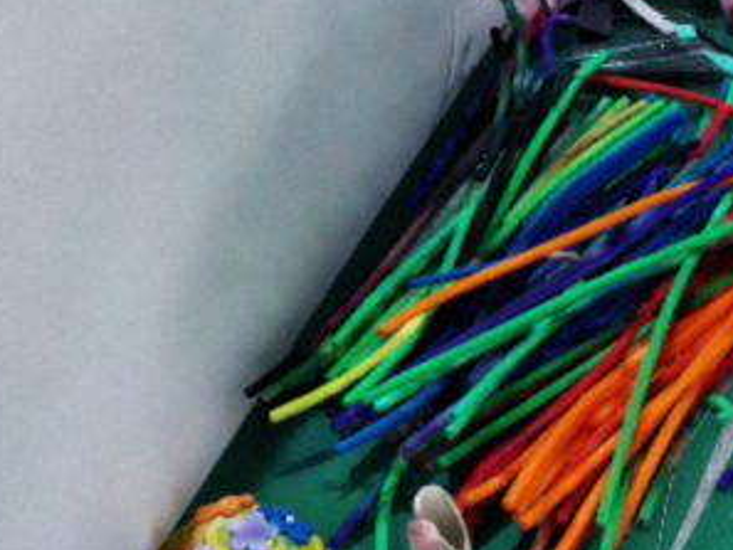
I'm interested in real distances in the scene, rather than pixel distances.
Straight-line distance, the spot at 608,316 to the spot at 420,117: 21 cm.
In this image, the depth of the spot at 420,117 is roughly 138 cm.
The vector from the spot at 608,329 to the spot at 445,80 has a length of 24 cm.
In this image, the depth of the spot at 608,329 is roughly 122 cm.
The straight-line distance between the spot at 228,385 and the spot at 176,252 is 11 cm.
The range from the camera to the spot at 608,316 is 123 cm.
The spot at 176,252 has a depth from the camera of 111 cm.
